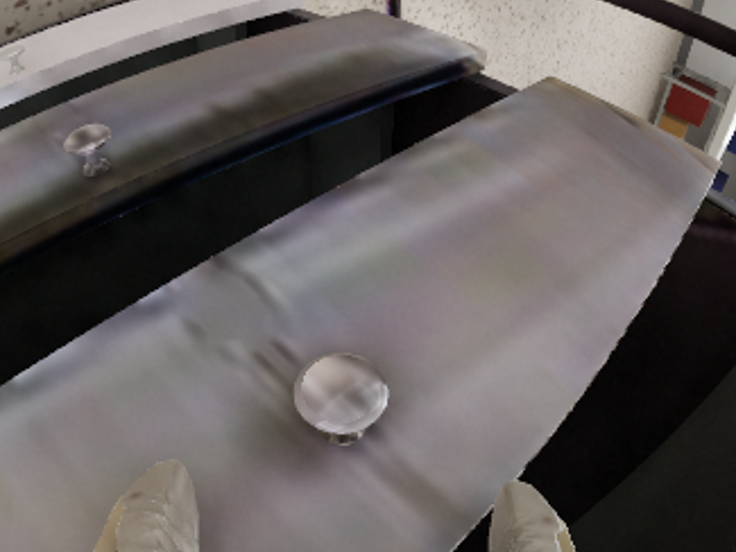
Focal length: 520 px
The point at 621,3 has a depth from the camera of 99.2 centimeters.
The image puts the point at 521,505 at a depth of 10.3 centimeters.
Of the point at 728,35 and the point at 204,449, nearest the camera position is the point at 204,449.
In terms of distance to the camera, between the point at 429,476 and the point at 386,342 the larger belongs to the point at 386,342.
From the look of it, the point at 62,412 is 15.4 centimeters from the camera.
